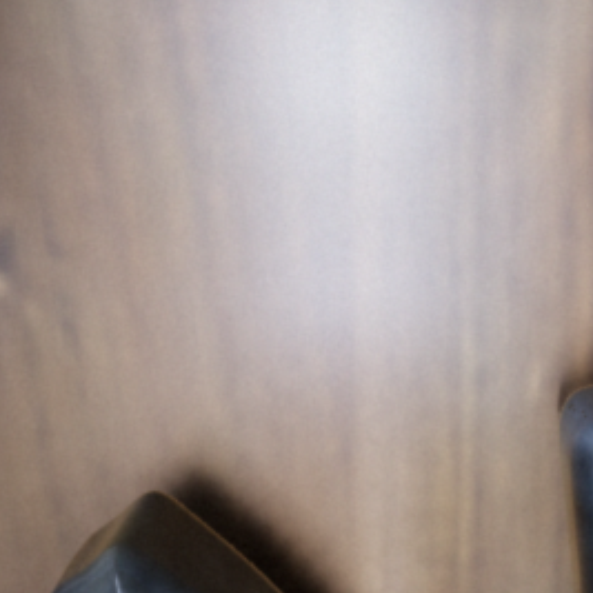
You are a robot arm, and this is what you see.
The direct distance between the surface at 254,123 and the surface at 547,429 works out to 6.0 cm.
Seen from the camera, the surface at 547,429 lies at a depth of 12.2 cm.
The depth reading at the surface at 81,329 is 13.0 cm.
